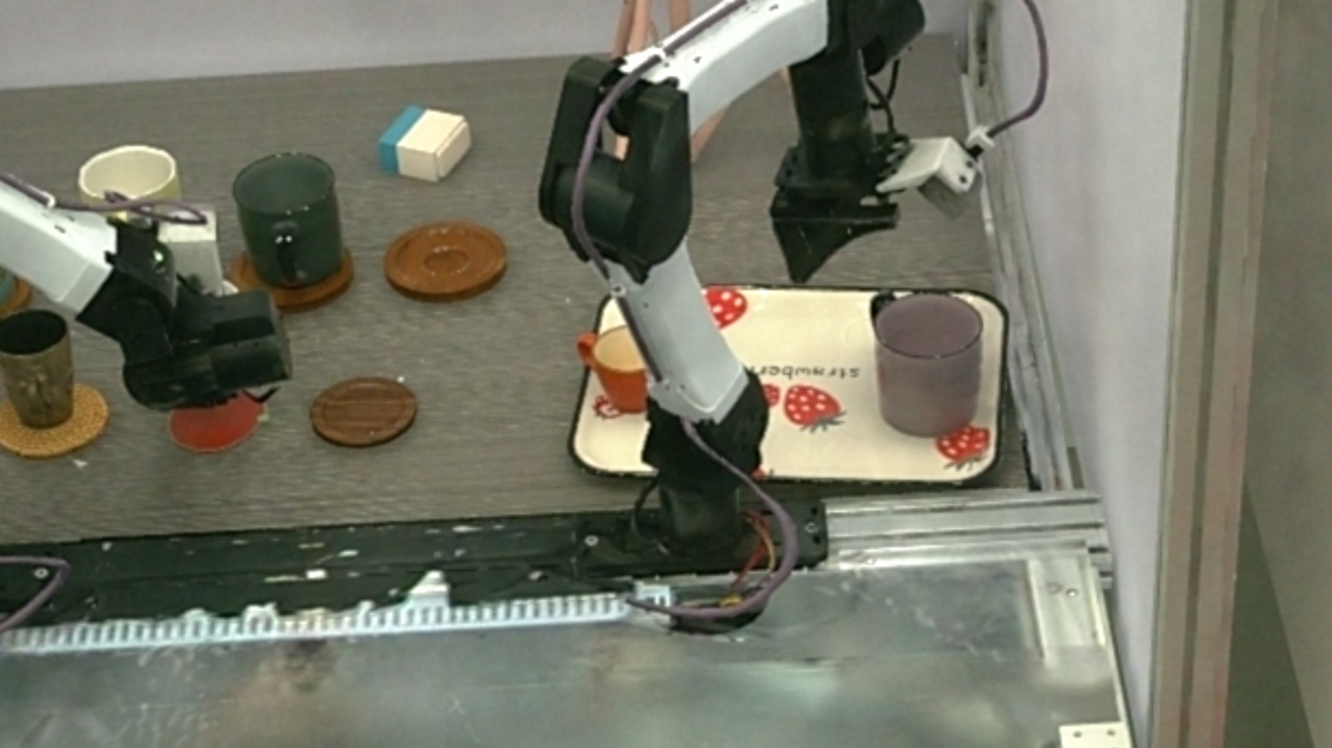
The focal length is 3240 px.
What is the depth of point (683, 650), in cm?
246.1
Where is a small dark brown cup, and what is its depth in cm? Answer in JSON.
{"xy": [16, 347], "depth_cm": 270.8}
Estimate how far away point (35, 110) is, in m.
3.113
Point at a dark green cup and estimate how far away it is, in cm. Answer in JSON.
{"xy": [271, 206], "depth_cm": 287.0}
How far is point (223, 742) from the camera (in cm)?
240.9
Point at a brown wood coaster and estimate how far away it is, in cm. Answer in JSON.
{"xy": [428, 254], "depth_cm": 288.0}
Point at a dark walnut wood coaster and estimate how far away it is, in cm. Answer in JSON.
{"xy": [336, 411], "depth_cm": 271.0}
